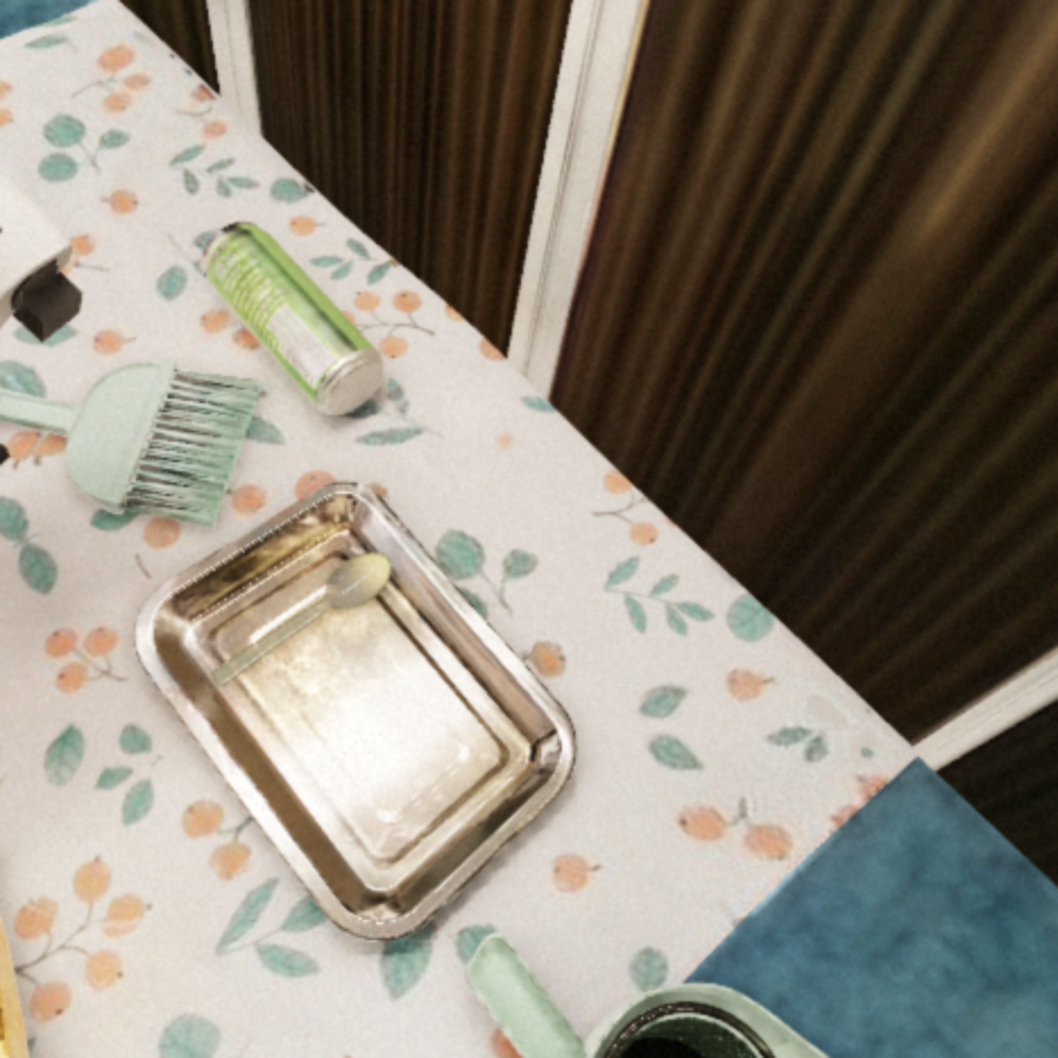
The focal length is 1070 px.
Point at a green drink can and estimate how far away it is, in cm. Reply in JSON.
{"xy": [343, 352], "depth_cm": 71.7}
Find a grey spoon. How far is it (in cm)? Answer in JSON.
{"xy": [343, 583], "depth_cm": 69.4}
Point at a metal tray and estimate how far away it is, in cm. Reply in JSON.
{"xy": [365, 746], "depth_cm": 64.6}
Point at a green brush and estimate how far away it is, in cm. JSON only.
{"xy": [130, 406], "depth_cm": 73.1}
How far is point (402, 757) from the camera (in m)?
0.645
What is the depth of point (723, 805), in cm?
65.3
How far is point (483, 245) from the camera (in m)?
0.889
